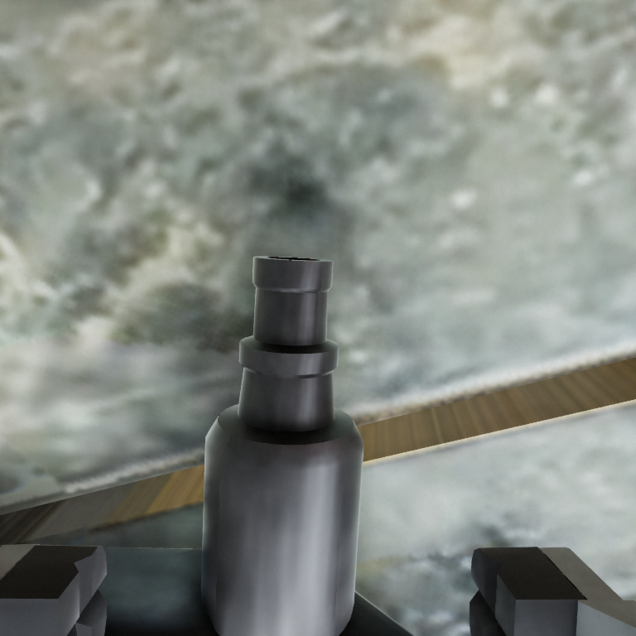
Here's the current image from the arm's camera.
Could you estimate how far pixel (258, 476) is from the fingertips of the gripper?
About 18 mm.
Teleop here — fingers closer to pixel (264, 266) or pixel (282, 614)?
Pixel (282, 614).
